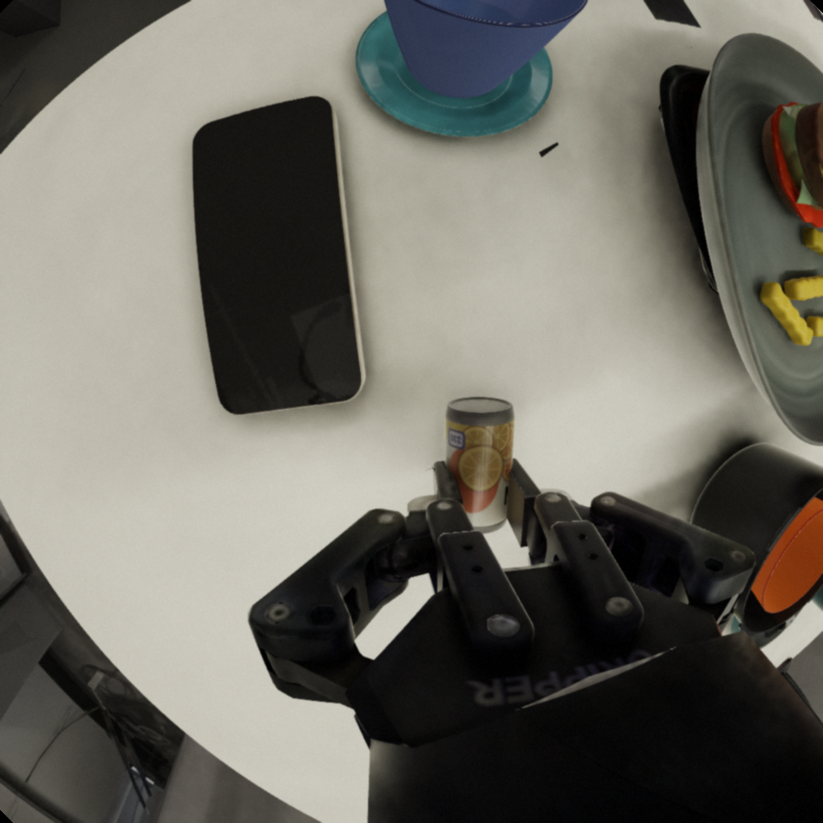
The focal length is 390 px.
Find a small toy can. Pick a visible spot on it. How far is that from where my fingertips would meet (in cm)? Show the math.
Where the fingertips would meet: pixel (474, 482), depth ≈ 16.8 cm
Small toy can: pixel (488, 456), depth ≈ 14.4 cm
Forward = object depth - fingertip depth = 14.4 - 16.8 = -2.4 cm
Right of the fingertips ≈ 0.1 cm
Down from the fingertips ≈ -1.4 cm
Total distance = sqrt(forward^2 + right^2 + down^2) = sqrt((-2.4)^2 + 0.1^2 + (-1.4)^2) = 2.8 cm
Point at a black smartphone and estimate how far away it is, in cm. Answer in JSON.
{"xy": [263, 330], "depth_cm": 16.6}
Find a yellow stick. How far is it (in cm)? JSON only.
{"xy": [775, 300], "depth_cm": 13.6}
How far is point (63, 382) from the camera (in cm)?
18.1
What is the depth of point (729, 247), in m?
0.113
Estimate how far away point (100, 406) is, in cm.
18.6
